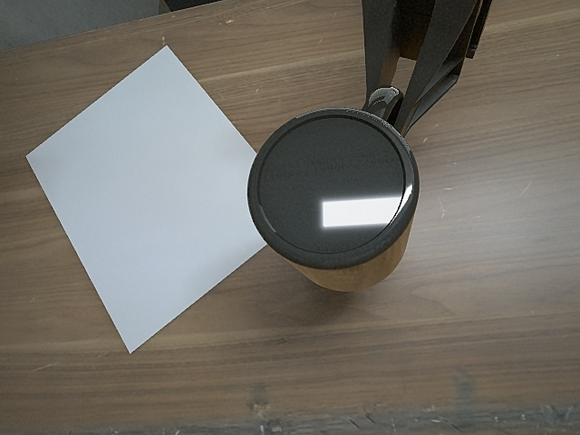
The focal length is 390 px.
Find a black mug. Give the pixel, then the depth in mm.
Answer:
(324, 192), 203 mm

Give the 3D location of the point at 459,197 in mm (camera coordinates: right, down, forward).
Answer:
(154, -18, 355)

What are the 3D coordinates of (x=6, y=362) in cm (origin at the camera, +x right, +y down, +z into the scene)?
(-29.1, 14.9, 40.2)

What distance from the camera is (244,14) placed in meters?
0.465

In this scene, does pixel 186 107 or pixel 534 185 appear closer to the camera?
pixel 534 185

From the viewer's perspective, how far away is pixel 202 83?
1.474 ft

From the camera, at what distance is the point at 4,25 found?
90.9cm

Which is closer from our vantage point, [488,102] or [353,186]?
[353,186]

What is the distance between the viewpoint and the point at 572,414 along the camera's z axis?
0.963 feet

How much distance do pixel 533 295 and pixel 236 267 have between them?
258 millimetres

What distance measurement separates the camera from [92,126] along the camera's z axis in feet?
1.514

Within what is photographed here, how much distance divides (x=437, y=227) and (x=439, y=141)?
0.275 ft

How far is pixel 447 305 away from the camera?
1.088 feet

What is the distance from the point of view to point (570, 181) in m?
0.339

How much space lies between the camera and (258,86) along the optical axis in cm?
43.2

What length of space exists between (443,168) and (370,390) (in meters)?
0.208

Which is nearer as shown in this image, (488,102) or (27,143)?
(488,102)

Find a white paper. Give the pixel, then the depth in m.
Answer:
(128, 191), 0.426 m

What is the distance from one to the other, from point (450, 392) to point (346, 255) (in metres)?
0.201
